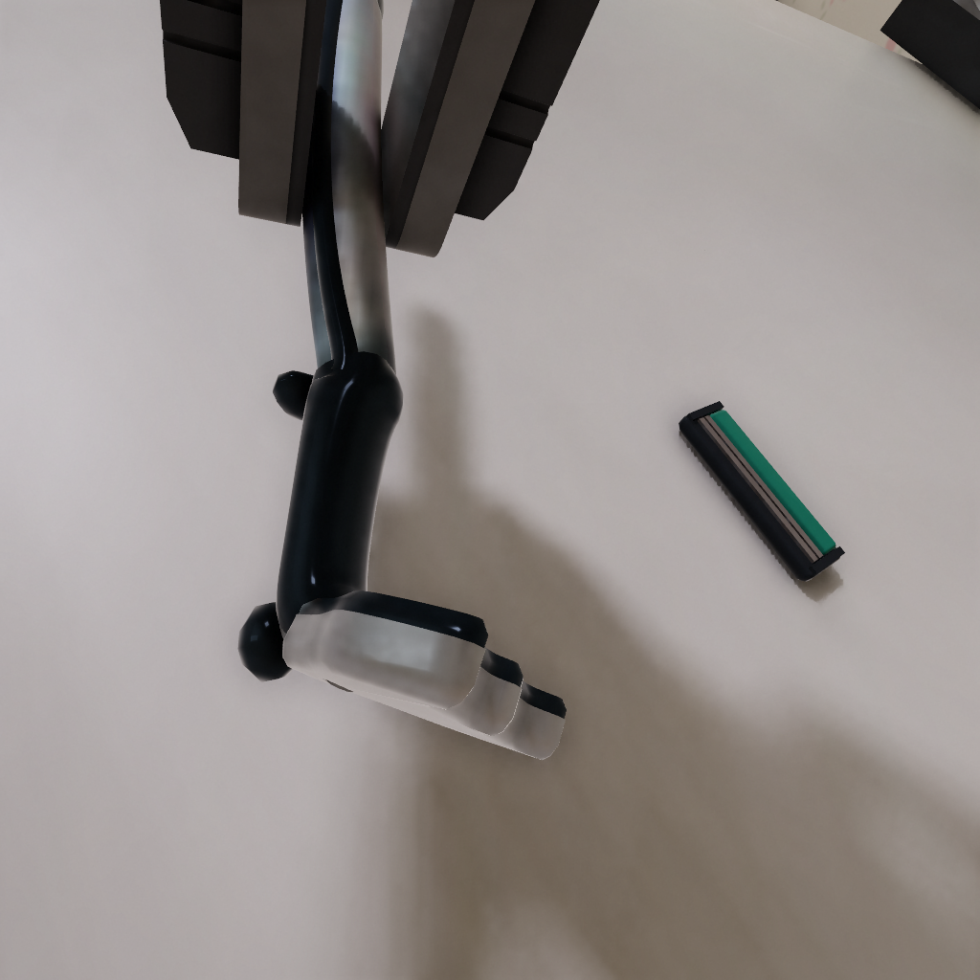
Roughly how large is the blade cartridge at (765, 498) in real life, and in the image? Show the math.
Physical size ≈ 3.8 cm
Edges: (693, 411), (824, 570)
Apparent size = √((824 − 693)² + (570 − 411)²) = 206 px
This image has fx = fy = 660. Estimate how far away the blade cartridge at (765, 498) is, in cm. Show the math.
Distance from the camera = focal length × physical size ÷ apparent size = 660 × 3.8 ÷ 206 = 12.2 cm
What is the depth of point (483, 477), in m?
0.114
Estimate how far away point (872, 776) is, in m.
0.108
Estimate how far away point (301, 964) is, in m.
0.072
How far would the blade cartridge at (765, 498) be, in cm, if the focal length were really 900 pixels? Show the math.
Distance from the camera = focal length × physical size ÷ apparent size = 900 × 3.8 ÷ 206 = 16.6 cm
